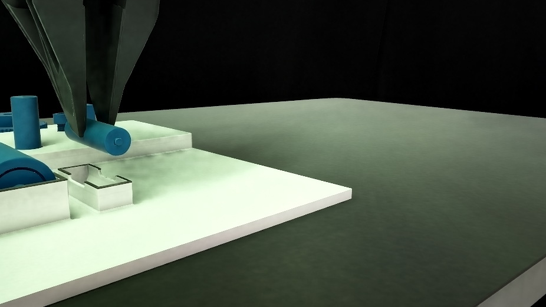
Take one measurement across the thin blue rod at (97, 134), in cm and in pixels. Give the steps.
Physical span ≈ 1.5 cm
Opposite edges: (93, 148), (101, 122)
Span in pixels = sqrt((101 - 93)^2 + (148 - 122)^2) = 27 px
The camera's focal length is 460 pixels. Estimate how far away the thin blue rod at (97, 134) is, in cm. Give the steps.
Distance = focal length * physical span / span in pixels = 460 * 1.5 / 27 = 25.6 cm
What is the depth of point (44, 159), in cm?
30.5
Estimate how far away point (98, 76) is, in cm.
25.3
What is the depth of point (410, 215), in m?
0.250
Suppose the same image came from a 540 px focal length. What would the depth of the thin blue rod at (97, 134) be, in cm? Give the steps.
Distance = focal length * physical span / span in pixels = 540 * 1.5 / 27 = 30.0 cm
